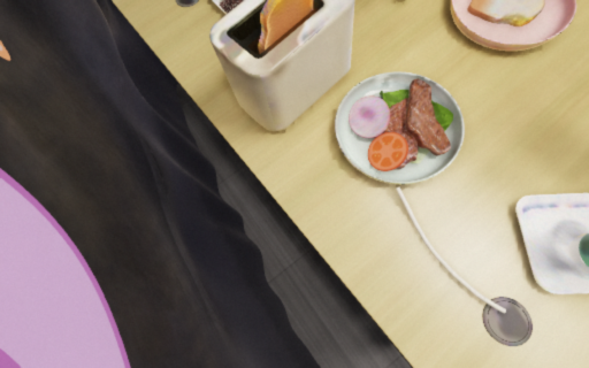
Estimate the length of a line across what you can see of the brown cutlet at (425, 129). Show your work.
True size ≈ 13.3 cm
Edges: (410, 83), (434, 155)
Size in pixels = √((434 - 410)² + (155 - 83)²) = 76 px
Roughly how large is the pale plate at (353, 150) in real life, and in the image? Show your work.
True size ≈ 21.3 cm
Edges: (335, 128), (464, 128)
Size in pixels = 464 - 335 = 129 px
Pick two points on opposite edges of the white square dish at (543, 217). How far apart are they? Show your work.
True size ≈ 14.5 cm
Edges: (552, 194), (552, 293)
Size in pixels = 293 - 194 = 99 px
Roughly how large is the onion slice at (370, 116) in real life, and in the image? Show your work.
True size ≈ 7.1 cm
Edges: (348, 116), (389, 116)
Size in pixels = 389 - 348 = 41 px
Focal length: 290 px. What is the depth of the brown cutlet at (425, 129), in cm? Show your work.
Depth = focal length × true size / size in pixels = 290 × 13.3 / 76 = 50.8 cm
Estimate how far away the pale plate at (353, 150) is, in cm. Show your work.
Depth = focal length × true size / size in pixels = 290 × 21.3 / 129 = 47.9 cm
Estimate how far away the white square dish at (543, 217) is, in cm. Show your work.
Depth = focal length × true size / size in pixels = 290 × 14.5 / 99 = 42.5 cm
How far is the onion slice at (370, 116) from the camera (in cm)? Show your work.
Depth = focal length × true size / size in pixels = 290 × 7.1 / 41 = 50.2 cm
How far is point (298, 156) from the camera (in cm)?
51.9
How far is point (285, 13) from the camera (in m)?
0.385
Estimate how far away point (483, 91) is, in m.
0.518
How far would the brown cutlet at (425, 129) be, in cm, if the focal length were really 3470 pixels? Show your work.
Depth = focal length × true size / size in pixels = 3470 × 13.3 / 76 = 607.2 cm
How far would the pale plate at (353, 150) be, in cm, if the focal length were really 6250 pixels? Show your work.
Depth = focal length × true size / size in pixels = 6250 × 21.3 / 129 = 1032.0 cm
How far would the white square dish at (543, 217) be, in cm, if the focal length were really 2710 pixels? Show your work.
Depth = focal length × true size / size in pixels = 2710 × 14.5 / 99 = 396.9 cm
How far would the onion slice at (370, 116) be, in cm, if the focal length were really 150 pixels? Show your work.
Depth = focal length × true size / size in pixels = 150 × 7.1 / 41 = 26.0 cm
